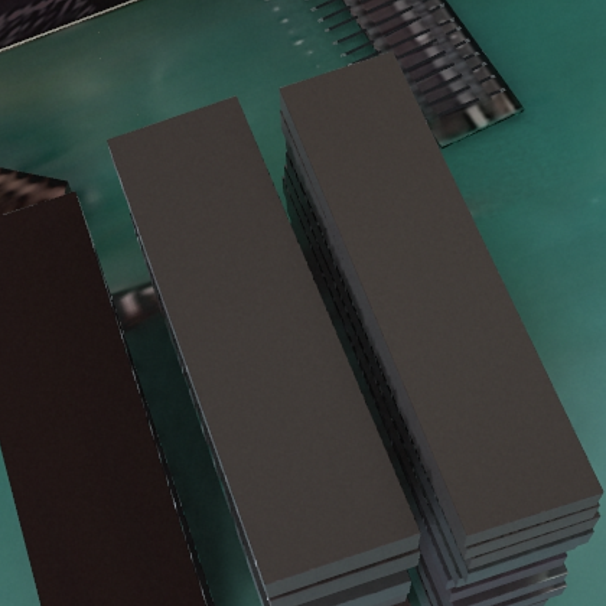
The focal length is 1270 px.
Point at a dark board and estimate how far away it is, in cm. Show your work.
Position in the image: (78, 378)
Edge pixels: (2, 454), (145, 409)
Span in pixels = sqrt((145 - 2)**2 + (454 - 409)**2) = 150 px
Actual span ~ 8.1 cm
Distance = focal length * actual span / span in pixels = 1270 * 8.1 / 150 = 68.6 cm
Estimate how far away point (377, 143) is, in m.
0.649
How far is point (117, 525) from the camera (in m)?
0.656
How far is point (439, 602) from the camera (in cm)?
71.0
